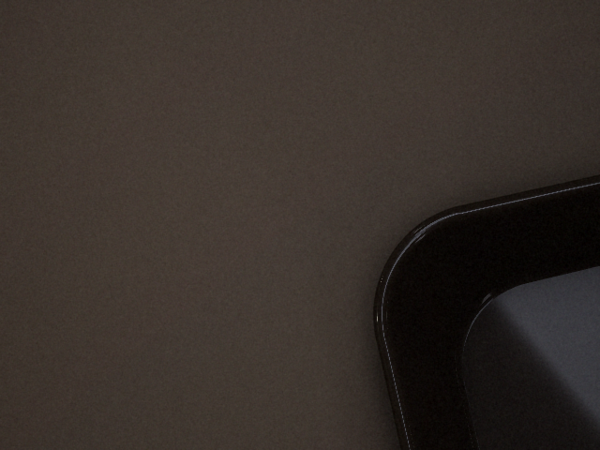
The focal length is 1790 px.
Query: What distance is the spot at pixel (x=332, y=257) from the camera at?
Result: 47.6 cm.
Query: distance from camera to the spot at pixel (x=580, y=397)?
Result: 45.9 cm.
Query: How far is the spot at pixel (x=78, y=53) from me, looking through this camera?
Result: 49.3 cm.
